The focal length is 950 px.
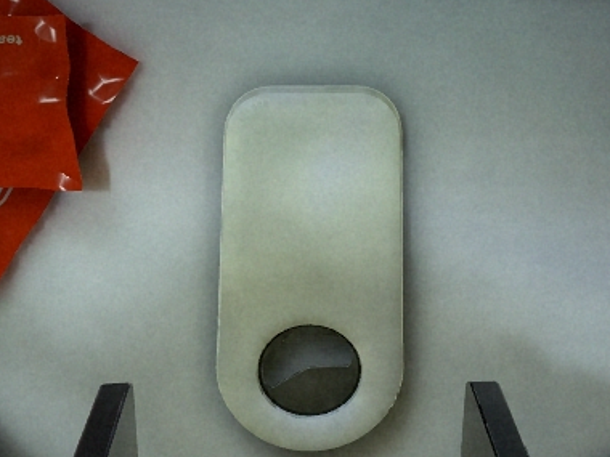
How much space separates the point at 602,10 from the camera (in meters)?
0.231

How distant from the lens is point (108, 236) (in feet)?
0.822

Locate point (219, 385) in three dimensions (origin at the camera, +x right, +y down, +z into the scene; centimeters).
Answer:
(-2.4, 4.3, 25.9)

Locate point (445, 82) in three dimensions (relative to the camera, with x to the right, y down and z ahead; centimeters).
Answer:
(3.5, -3.6, 23.7)

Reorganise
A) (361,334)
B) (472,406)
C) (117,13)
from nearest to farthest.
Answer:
(472,406) < (117,13) < (361,334)

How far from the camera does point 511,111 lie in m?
0.240

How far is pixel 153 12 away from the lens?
9.07 inches

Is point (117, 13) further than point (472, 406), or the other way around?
point (117, 13)

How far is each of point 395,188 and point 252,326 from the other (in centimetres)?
5.3

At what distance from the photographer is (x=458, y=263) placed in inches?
10.01

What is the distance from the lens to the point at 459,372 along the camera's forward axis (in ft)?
0.873

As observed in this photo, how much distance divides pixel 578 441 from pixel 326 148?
0.117m

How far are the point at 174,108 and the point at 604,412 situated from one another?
148 millimetres

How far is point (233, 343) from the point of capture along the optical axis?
0.252 metres

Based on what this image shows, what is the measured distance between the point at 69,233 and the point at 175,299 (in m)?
0.033

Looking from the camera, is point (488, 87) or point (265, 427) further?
point (265, 427)

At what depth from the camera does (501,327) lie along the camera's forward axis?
261 mm
